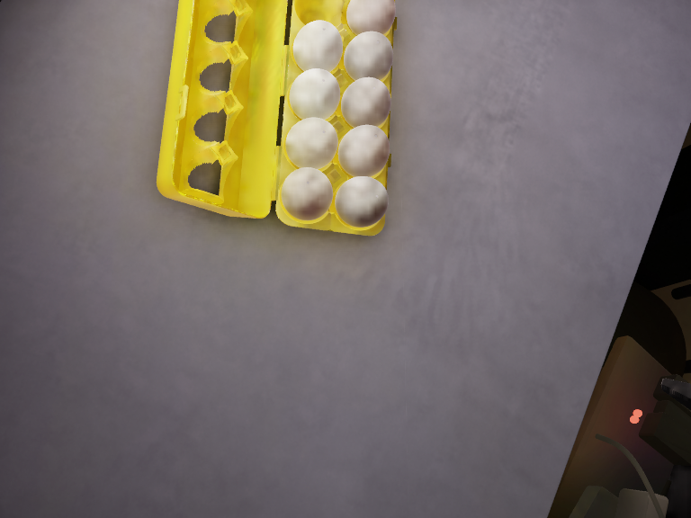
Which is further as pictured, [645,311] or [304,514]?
[645,311]

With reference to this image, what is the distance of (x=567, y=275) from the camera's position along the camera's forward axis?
72.5 centimetres

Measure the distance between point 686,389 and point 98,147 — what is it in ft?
1.527

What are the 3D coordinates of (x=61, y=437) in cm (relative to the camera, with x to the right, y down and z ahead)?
(-20.9, 13.2, 58.5)

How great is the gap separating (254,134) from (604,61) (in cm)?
36.8

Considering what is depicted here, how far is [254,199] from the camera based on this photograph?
0.648 meters

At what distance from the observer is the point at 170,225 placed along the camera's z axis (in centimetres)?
64.0

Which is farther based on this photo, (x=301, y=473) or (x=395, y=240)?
(x=395, y=240)

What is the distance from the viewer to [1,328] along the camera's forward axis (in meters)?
0.590

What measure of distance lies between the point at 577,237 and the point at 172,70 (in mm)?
391

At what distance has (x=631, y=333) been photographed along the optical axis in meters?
1.325

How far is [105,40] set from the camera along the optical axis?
2.166 feet

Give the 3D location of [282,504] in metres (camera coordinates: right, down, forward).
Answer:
(-0.048, 0.191, 0.615)

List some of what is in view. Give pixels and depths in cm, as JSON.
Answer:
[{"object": "white egg", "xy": [360, 53], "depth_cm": 65.9}]

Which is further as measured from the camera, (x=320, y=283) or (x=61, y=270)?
(x=320, y=283)

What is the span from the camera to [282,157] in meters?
0.650

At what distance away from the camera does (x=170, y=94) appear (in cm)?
61.4

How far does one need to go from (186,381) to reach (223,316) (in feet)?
0.194
